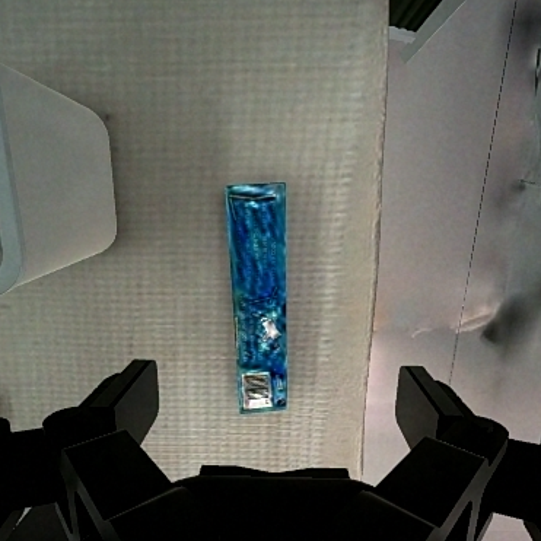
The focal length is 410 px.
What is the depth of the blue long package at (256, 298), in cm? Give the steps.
Actual size: about 21.0 cm
Endpoints: (255, 183), (258, 412)
Size in the image = sqrt((258 - 255)^2 + (412 - 183)^2) = 229 px
Depth = focal length * actual size / size in the image = 410 * 21.0 / 229 = 37.6 cm
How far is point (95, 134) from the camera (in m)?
0.34
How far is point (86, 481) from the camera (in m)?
0.07
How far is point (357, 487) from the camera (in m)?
0.08
